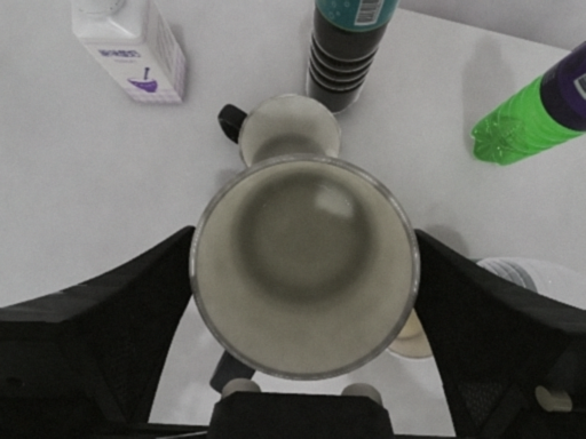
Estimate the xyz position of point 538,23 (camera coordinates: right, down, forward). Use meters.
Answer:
(0.280, -0.224, 0.313)

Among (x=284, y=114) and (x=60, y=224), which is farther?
(x=60, y=224)

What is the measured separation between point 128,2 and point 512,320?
1.002ft

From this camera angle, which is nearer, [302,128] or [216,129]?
[302,128]

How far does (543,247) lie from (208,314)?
36.3cm

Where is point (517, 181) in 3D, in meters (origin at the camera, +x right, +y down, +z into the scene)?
(0.253, -0.043, 0.308)

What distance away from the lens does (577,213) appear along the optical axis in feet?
0.997

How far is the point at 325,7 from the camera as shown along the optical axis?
0.621 feet

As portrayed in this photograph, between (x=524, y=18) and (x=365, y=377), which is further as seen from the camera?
(x=524, y=18)

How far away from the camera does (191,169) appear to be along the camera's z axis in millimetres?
306

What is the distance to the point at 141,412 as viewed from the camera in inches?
3.12

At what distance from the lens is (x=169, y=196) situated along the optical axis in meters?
0.301

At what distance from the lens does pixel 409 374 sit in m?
0.279

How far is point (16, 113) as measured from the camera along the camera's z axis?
12.29 inches

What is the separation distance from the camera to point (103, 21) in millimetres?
213

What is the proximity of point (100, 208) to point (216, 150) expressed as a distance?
14.1 cm

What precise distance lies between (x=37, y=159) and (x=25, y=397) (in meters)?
0.351
